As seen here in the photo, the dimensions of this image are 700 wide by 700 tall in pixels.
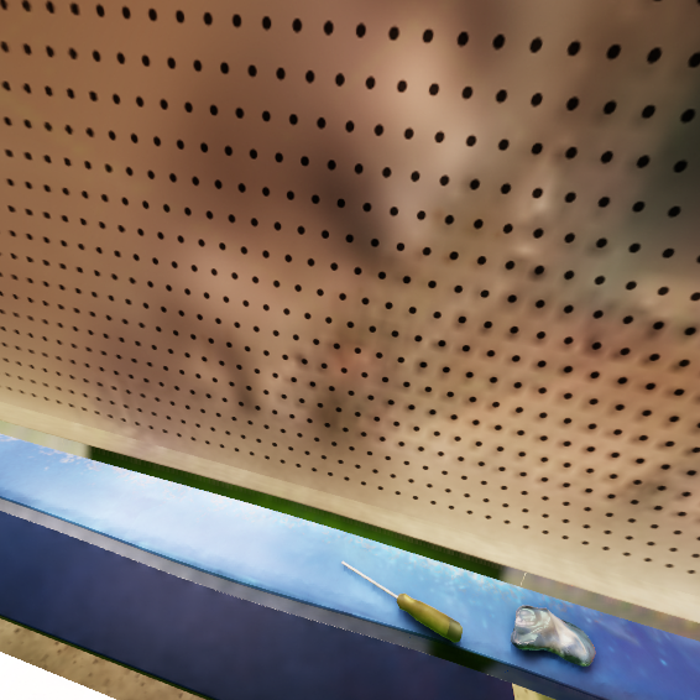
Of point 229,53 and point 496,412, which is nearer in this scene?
point 229,53

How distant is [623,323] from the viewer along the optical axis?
6.85 inches

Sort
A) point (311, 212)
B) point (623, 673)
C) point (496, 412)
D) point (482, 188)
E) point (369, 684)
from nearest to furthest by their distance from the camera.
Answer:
point (482, 188)
point (311, 212)
point (496, 412)
point (623, 673)
point (369, 684)

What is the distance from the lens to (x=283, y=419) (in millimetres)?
258

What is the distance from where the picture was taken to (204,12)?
161mm

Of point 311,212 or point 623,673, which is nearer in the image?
point 311,212

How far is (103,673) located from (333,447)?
1.131 m

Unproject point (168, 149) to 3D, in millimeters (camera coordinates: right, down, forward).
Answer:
(-105, -116, 190)

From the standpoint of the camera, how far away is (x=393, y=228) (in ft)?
0.592

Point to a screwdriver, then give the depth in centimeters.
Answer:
(452, 627), 30.7 centimeters

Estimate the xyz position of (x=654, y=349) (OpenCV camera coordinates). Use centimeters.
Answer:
(16.9, 0.1, 17.6)

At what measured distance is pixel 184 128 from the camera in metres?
0.184

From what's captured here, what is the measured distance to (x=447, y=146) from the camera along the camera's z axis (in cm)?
16.0

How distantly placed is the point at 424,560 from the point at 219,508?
27.7cm

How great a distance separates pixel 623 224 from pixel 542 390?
0.097m

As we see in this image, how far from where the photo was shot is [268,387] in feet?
0.811

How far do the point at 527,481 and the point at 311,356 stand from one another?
0.185 meters

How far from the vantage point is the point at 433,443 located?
0.234 meters
